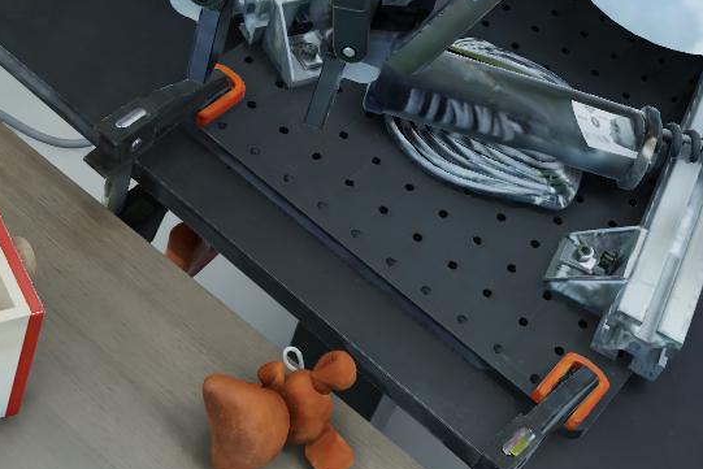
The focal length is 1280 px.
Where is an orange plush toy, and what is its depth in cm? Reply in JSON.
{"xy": [252, 413], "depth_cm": 60.1}
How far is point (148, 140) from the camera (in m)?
0.695
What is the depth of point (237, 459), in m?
0.607
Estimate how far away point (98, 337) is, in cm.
65.2
